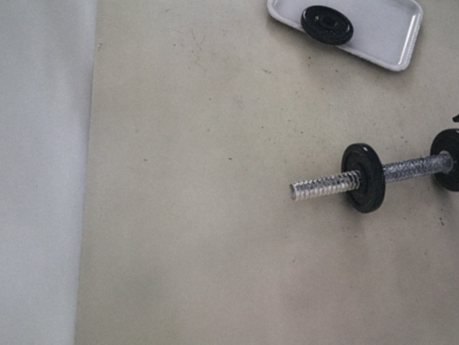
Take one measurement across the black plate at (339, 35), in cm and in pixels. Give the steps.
True size ~ 9.1 cm
Opposite edges: (301, 15), (352, 35)
Size in pixels = sqrt((352 - 301)**2 + (35 - 15)**2) = 55 px
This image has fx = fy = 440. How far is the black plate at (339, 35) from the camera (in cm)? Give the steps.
Depth = focal length * true size / size in pixels = 440 * 9.1 / 55 = 72.8 cm
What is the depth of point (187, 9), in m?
0.718
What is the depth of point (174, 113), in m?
0.625
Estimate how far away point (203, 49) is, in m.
0.689
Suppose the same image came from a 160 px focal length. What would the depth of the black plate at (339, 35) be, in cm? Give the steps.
Depth = focal length * true size / size in pixels = 160 * 9.1 / 55 = 26.5 cm
